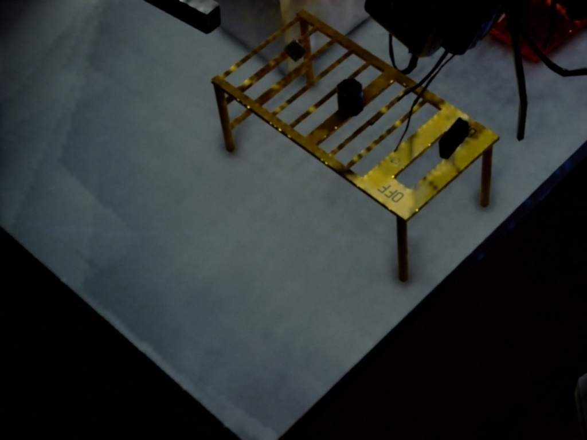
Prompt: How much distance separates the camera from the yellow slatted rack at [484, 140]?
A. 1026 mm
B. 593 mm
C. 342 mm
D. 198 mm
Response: A

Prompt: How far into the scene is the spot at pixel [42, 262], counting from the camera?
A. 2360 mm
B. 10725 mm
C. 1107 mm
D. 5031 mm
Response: C

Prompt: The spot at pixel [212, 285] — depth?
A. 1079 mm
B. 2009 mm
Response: A

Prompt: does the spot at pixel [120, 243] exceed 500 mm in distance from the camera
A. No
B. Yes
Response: B

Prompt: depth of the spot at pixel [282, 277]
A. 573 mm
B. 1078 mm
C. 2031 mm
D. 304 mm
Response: B

